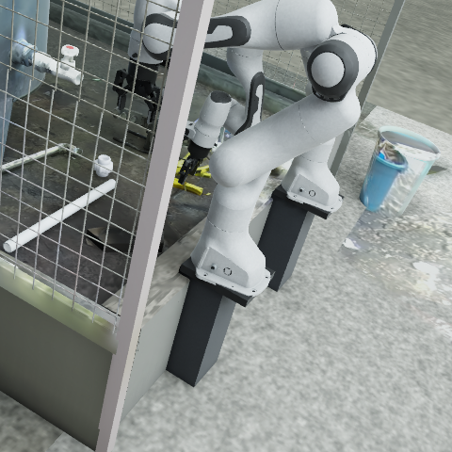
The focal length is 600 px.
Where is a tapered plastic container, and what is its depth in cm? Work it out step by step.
Location: (391, 186)
Edge pixels: (384, 215), (412, 131)
Apparent span = √((412 − 384)² + (215 − 131)²) = 89 px
True span ≈ 45.1 cm
Distance = focal length × true span / apparent span = 600 × 45.1 / 89 = 304.0 cm
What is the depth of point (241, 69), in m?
1.824
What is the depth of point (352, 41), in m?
1.186
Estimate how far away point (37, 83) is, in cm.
198.8
